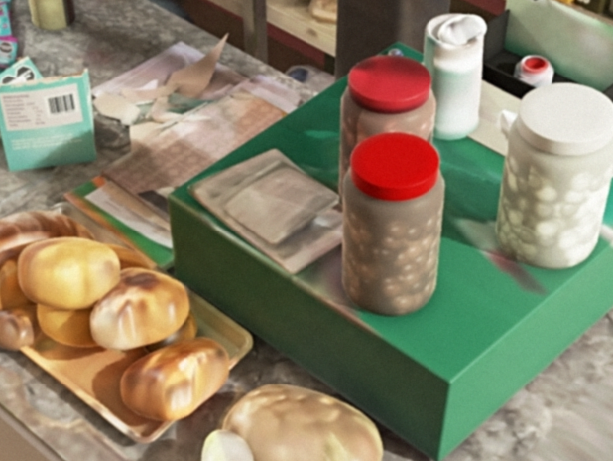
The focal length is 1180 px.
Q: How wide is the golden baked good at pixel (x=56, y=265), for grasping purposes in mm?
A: 103 millimetres.
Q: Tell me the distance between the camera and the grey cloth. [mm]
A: 1143 millimetres.
